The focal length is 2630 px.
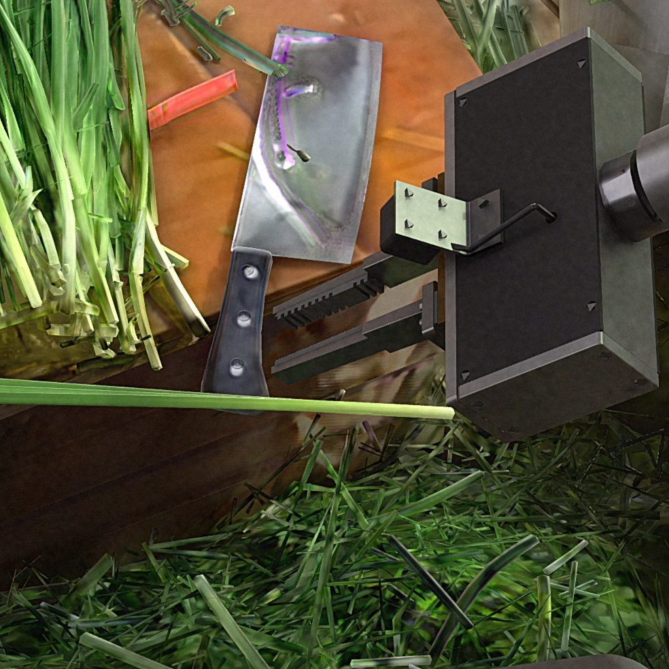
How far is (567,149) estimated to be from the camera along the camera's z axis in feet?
3.590

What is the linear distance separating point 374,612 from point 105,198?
0.291 metres

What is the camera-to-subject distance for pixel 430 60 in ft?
5.004

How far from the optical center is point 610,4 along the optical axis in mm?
1649

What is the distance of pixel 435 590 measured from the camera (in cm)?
150.4

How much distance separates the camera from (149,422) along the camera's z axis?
1.543 metres

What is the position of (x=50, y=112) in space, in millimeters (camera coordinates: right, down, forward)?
(-154, -120, 1425)

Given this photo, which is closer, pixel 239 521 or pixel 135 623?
pixel 135 623

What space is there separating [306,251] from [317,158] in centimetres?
6.5

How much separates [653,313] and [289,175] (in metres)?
0.431

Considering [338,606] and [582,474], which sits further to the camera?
[582,474]

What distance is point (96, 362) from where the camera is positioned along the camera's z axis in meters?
1.405

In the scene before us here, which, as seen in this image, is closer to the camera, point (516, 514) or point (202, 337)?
point (202, 337)

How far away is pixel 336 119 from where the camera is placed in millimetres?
1495

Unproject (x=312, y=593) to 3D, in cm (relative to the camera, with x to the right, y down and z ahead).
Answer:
(-1.3, 14.8, 150.2)

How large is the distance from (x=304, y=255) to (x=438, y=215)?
0.342 m

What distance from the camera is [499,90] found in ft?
3.733
